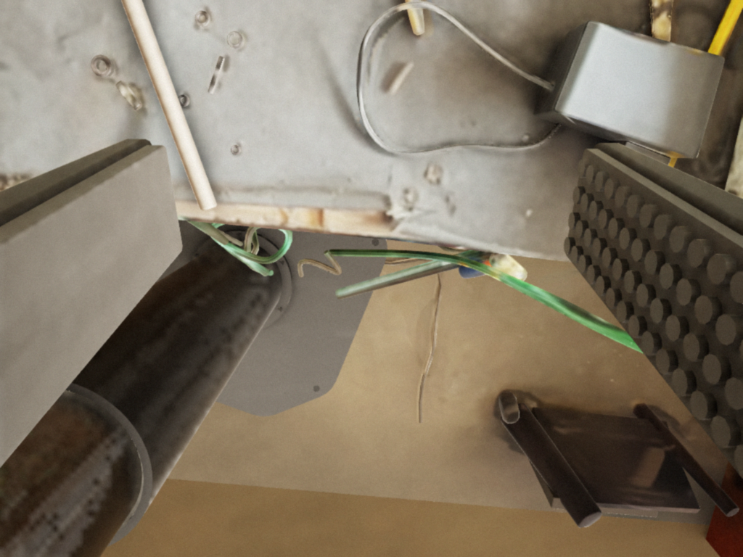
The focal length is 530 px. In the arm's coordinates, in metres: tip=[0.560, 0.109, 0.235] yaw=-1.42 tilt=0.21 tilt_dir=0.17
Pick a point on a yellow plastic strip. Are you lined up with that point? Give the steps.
Yellow plastic strip: at (722, 33)
Going straight down, the gripper lands at: (375, 160)
Gap right in the image ≈ 0.153 m
Gap up in the image ≈ 0.057 m
Image right, in the arm's axes = (cos(yaw), sin(yaw)) = (cos(-1.42), sin(-1.42)) = (0.150, -0.989)
Image up, in the arm's axes = (-sin(yaw), cos(yaw)) = (0.989, 0.150)
Move = gap right × image right + gap up × image up = 0.153 × (0.150, -0.989) + 0.057 × (0.989, 0.150) = (0.079, -0.143) m
Target = tip + move = (0.560, 0.109) + (0.079, -0.143) = (0.639, -0.034) m
Distance to move = √(0.079² + (-0.143)²) = 0.163 m
Lined up (within 0.02 m)? 0.163 ≥ 0.02, so no
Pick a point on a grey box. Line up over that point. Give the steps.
Grey box: at (598, 86)
Going straight down, the gripper lands at: (375, 160)
Gap right in the image ≈ 0.094 m
Gap up in the image ≈ 0.031 m
Image right, in the arm's axes = (cos(yaw), sin(yaw)) = (cos(-1.42), sin(-1.42)) = (0.150, -0.989)
Image up, in the arm's axes = (-sin(yaw), cos(yaw)) = (0.989, 0.150)
Move = gap right × image right + gap up × image up = 0.094 × (0.150, -0.989) + 0.031 × (0.989, 0.150) = (0.045, -0.088) m
Target = tip + move = (0.560, 0.109) + (0.045, -0.088) = (0.605, 0.021) m
Distance to move = √(0.045² + (-0.088)²) = 0.099 m
Lined up to begin with (within 0.02 m)? 0.099 ≥ 0.02, so no
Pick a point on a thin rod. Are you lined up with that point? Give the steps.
Thin rod: at (194, 164)
Going straight down, the gripper lands at: (375, 160)
Gap right in the image ≈ -0.086 m
Gap up in the image ≈ -0.003 m
Image right, in the arm's axes = (cos(yaw), sin(yaw)) = (cos(-1.42), sin(-1.42)) = (0.150, -0.989)
Image up, in the arm's axes = (-sin(yaw), cos(yaw)) = (0.989, 0.150)
Move = gap right × image right + gap up × image up = -0.086 × (0.150, -0.989) + (-0.003) × (0.989, 0.150) = (-0.016, 0.085) m
Target = tip + move = (0.560, 0.109) + (-0.016, 0.085) = (0.544, 0.194) m
Distance to move = √((-0.016)² + 0.085²) = 0.086 m
Lined up (within 0.02 m)? 0.086 ≥ 0.02, so no
